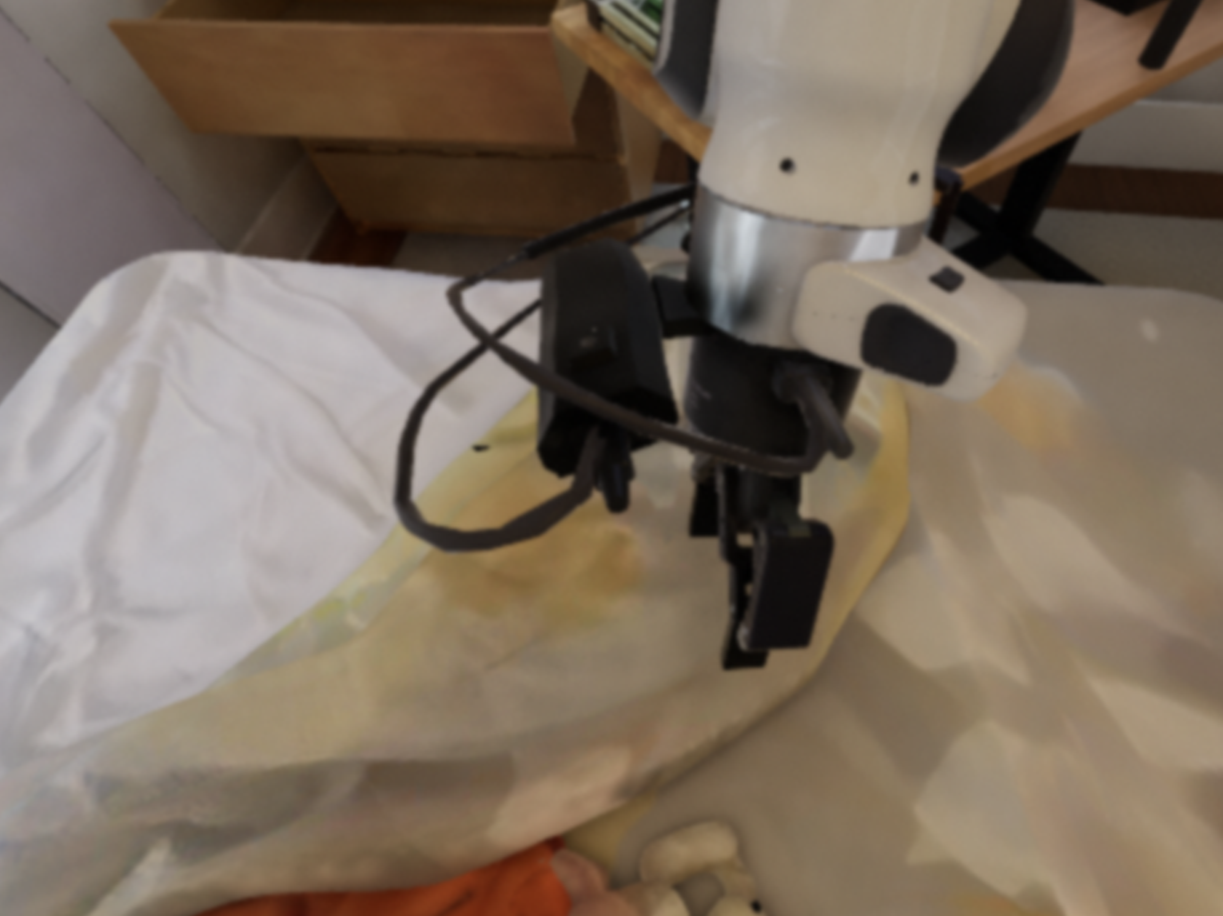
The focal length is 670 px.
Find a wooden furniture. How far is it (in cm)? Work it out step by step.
Location: (404, 182)
Edges: (333, 184), (624, 195)
Size in pixels = sqrt((624 - 333)**2 + (195 - 184)**2) = 291 px
Actual size ~ 76.7 cm
Distance from the camera = focal length * actual size / size in pixels = 670 * 76.7 / 291 = 176.6 cm
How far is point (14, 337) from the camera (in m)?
1.164
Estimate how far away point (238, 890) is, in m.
0.383
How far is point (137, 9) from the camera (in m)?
1.318
